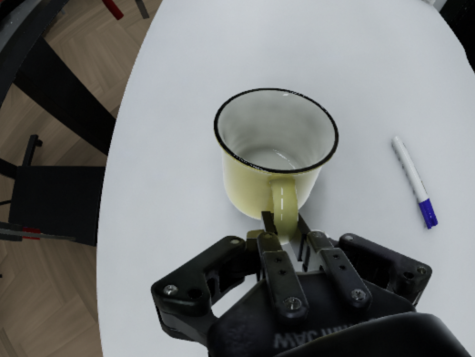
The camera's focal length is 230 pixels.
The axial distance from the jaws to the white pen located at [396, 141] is 9.4 centimetres.
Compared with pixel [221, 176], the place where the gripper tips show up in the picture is lower.
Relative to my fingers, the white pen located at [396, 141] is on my right.
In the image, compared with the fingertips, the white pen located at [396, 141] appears higher.
